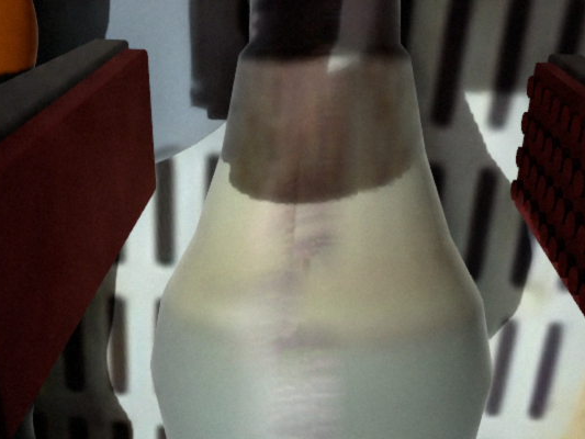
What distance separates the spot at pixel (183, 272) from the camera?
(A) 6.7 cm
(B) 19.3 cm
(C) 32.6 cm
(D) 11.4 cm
D
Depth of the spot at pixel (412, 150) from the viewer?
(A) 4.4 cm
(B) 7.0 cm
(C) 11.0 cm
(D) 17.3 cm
C
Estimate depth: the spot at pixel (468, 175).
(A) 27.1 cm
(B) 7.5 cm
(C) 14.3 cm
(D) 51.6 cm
C
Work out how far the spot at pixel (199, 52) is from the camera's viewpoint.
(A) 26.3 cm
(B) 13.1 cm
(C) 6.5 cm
B
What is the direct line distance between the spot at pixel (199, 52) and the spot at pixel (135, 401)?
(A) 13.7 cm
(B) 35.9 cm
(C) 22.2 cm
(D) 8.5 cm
D
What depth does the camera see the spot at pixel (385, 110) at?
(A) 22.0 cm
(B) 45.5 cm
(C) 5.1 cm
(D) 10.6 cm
D
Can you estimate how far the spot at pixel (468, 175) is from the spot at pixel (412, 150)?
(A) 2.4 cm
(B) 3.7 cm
B
